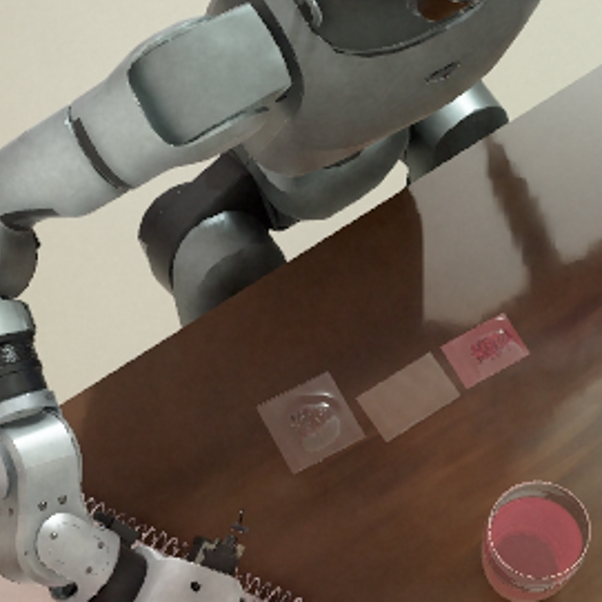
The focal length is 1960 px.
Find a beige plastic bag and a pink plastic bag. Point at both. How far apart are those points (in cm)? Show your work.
Beige plastic bag: at (434, 389), depth ~ 147.7 cm
Pink plastic bag: at (494, 343), depth ~ 149.2 cm
Offset in the image plane ~ 5.7 cm
Depth offset = 149.2 - 147.7 = 1.5 cm
Total distance = sqrt(offset in the image plane**2 + depth offset**2) = sqrt(5.7**2 + 1.5**2) = 5.9 cm
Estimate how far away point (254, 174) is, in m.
1.567
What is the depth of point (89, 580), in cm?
123.9
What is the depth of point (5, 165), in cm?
122.1
